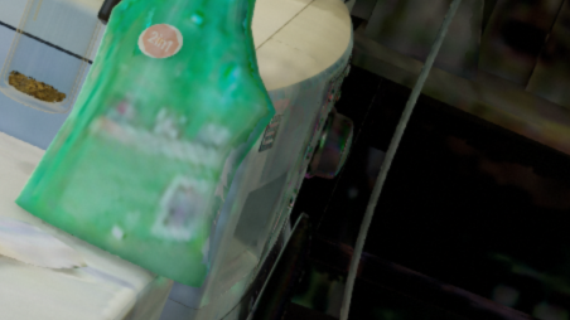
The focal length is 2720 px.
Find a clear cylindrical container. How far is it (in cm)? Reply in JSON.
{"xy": [56, 67], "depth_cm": 162.2}
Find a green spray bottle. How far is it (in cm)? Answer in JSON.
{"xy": [173, 78], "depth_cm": 150.5}
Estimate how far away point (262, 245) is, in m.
1.999
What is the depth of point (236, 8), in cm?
151.1
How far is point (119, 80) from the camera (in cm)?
151.7
